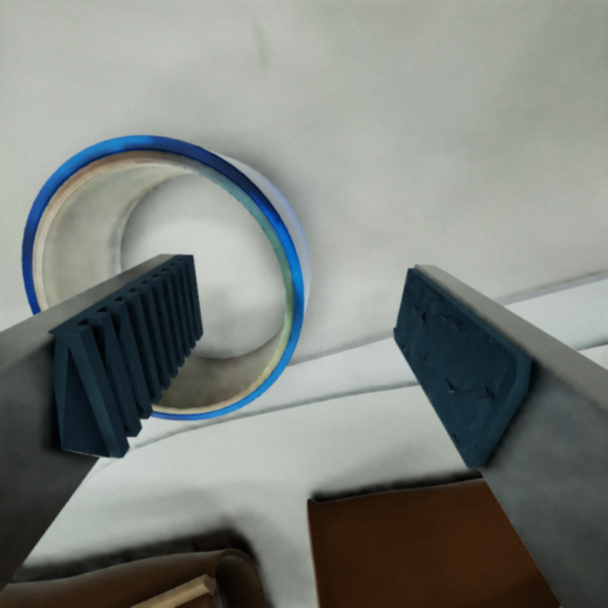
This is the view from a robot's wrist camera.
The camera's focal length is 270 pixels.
Query: depth check: the surface at [583, 59] beyond the surface at [175, 534]? Reply YES or NO.
Result: NO
Query: Is the blue tape roll at [57, 250] more distant from the camera than 0.2m? Reply YES or NO.
Result: NO
Query: The surface at [271, 450] is less than 0.1m from camera, true? Reply YES or NO.
Result: NO
Query: dist the blue tape roll at [57, 250] to the surface at [118, 284]? Measure in m. No need to be exact.
Result: 0.05m
